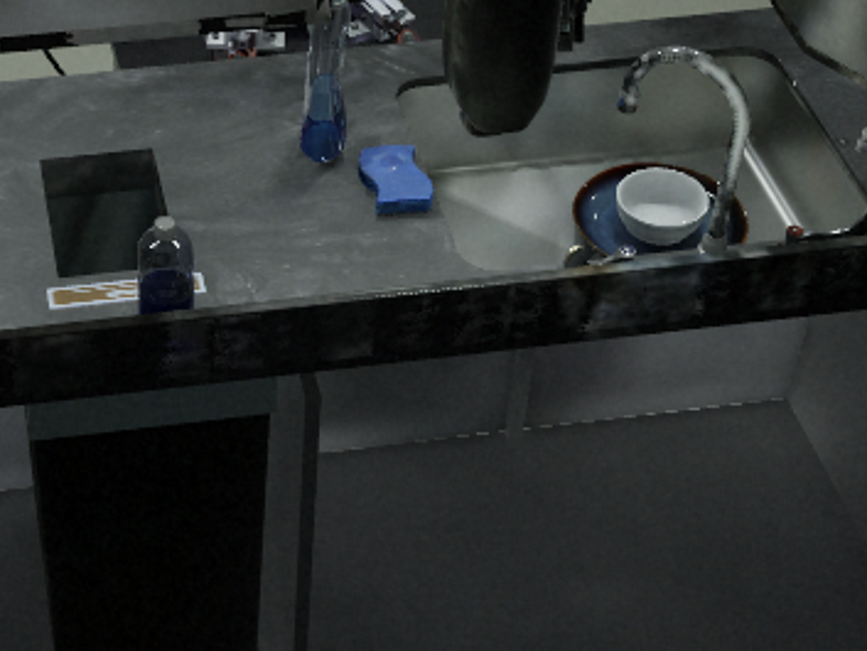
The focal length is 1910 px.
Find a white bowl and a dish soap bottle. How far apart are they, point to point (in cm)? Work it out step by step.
White bowl: pixel (642, 200), depth ≈ 254.1 cm
Dish soap bottle: pixel (325, 131), depth ≈ 236.2 cm
Offset across the image ≈ 44.3 cm
Depth offset = 254.1 − 236.2 = 17.9 cm
Distance = √(offset across the image² + depth offset²) = √(44.3² + 17.9²) = 47.8 cm
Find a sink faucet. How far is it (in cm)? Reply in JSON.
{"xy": [730, 175], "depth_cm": 210.8}
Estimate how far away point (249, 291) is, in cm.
222.7
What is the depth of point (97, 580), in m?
2.423
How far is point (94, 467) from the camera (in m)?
2.279
